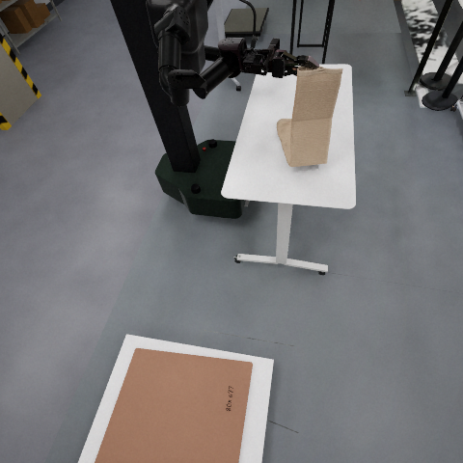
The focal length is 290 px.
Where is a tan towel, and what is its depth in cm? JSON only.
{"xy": [313, 90], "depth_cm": 112.2}
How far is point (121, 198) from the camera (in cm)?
249.0
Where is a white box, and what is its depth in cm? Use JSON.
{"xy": [254, 408], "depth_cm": 145.1}
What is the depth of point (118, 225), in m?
2.324
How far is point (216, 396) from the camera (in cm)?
148.7
